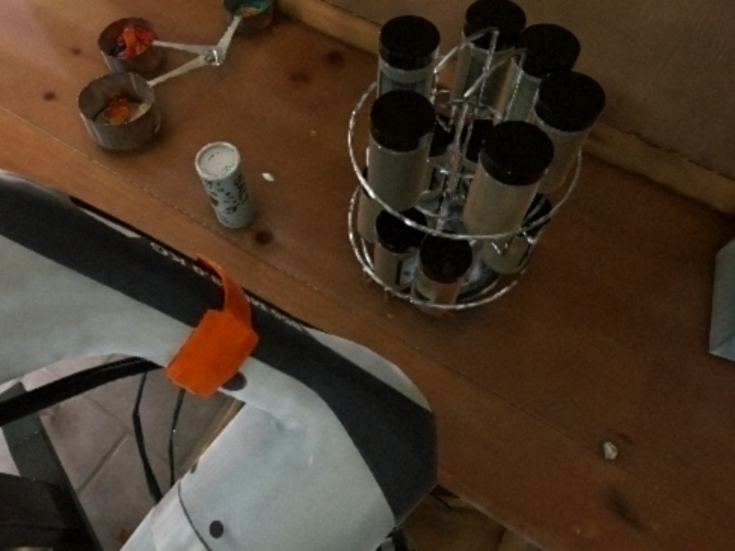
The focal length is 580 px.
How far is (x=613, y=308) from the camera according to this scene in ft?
1.905

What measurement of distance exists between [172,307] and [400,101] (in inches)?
9.29

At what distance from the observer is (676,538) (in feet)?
1.644

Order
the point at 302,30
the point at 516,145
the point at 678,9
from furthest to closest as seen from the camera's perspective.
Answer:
the point at 302,30
the point at 678,9
the point at 516,145

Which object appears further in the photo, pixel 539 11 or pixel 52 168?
pixel 52 168

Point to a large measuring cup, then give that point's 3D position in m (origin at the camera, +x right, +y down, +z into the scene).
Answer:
[100, 91], at (-0.311, -0.214, 0.647)

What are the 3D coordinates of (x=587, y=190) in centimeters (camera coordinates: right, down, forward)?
(23.5, -9.2, 63.6)

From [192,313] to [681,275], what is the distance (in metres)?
0.535

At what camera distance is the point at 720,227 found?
620 mm

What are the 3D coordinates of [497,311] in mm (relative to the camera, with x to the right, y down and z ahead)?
(124, 33, 577)

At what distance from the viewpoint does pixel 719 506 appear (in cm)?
51.1

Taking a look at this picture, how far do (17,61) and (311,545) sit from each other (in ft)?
2.377

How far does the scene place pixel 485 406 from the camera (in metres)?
0.540

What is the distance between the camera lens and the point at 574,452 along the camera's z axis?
1.726 ft

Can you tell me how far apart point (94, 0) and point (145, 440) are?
0.983m

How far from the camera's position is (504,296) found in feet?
1.915

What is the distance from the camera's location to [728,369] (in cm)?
55.9

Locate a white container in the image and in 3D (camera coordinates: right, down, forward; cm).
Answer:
(215, 174), at (-14.2, -9.4, 52.7)

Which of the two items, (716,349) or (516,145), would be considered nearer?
(516,145)
